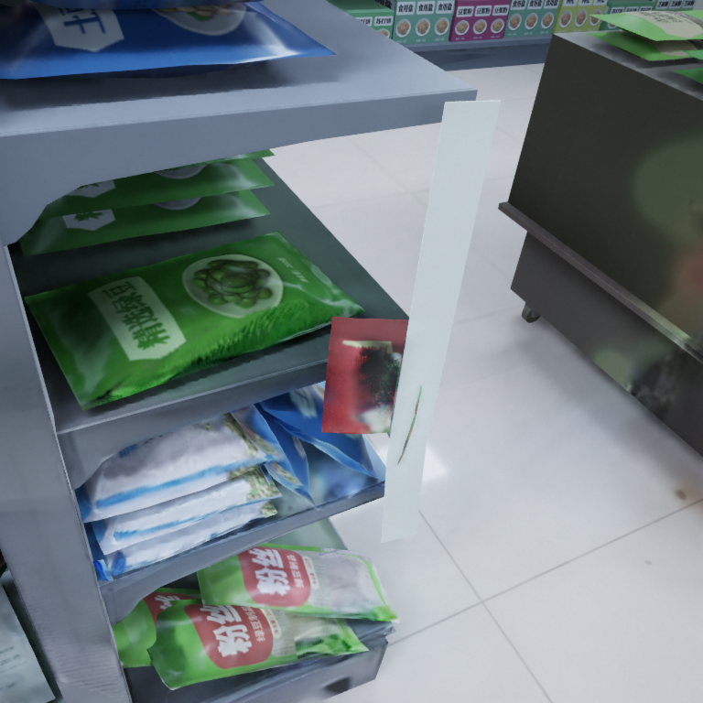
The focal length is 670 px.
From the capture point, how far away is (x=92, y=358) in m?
0.620

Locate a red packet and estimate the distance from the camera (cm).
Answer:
(362, 364), 65.4 cm

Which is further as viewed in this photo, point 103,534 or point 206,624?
point 206,624

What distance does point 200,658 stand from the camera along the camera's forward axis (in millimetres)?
893

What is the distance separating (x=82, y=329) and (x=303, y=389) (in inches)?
9.83

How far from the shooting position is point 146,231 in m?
0.793

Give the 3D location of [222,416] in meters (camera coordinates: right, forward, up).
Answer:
(-0.141, 0.741, -0.072)

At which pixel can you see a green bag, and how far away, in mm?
(103, 362), 613 mm

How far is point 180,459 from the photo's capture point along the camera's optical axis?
2.323 feet

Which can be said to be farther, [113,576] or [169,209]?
[169,209]

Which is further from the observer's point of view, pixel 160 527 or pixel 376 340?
pixel 160 527

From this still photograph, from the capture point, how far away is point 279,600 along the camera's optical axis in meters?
1.033

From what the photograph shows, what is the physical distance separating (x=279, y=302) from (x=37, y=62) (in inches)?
12.64

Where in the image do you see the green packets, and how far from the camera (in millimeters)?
(181,632), 904 millimeters

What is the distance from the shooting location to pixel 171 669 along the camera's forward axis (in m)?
0.864

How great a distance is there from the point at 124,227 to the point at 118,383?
0.864ft

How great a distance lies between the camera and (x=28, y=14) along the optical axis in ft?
1.559

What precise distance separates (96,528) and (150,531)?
56 millimetres

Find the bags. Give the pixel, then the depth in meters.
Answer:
(647, 30), 1.474 meters

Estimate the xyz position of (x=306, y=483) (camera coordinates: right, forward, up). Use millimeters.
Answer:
(-53, 796, -156)

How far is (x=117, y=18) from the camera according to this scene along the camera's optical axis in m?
0.465
